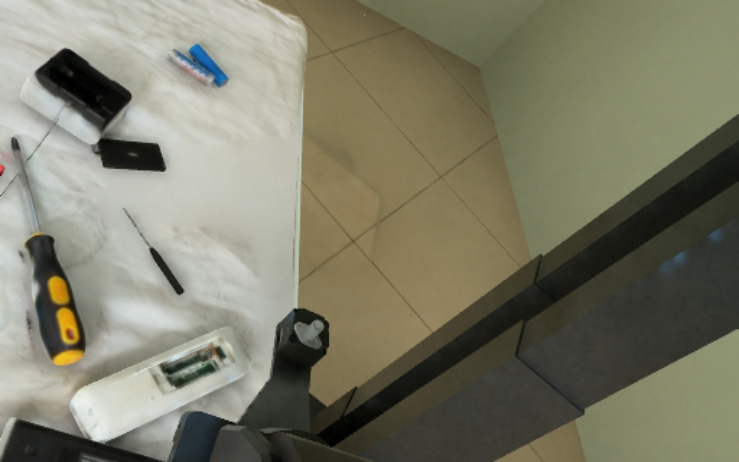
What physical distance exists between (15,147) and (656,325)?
49.8 centimetres

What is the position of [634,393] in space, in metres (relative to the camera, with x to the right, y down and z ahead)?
(0.697, 0.427, 1.949)

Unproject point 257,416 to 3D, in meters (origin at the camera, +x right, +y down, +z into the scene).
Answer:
(-0.063, 0.105, 0.419)

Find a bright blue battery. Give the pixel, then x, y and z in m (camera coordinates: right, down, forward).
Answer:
[199, 52], at (-0.175, -0.184, 0.762)

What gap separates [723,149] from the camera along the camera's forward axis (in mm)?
533

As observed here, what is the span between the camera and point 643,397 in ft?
6.31

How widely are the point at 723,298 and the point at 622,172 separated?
5.926ft

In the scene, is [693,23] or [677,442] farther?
[693,23]

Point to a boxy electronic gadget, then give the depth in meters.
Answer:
[80,98], 0.631 meters

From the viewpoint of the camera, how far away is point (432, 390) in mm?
668

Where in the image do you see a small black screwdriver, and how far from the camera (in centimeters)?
[165, 272], 59.6 centimeters

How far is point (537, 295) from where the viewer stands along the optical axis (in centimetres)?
65.3

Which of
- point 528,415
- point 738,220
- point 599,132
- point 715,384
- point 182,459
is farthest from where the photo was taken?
point 599,132

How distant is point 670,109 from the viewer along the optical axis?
2127mm

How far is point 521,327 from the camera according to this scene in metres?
0.60

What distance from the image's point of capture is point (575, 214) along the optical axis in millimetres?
2318

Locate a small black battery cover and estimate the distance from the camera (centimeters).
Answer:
(111, 153), 63.3 centimeters

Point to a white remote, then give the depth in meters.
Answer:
(218, 360), 0.567 meters

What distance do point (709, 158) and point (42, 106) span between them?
1.712 ft

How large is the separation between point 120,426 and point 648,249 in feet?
1.25

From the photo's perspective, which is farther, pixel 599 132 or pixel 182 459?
pixel 599 132

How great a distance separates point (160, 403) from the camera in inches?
20.18
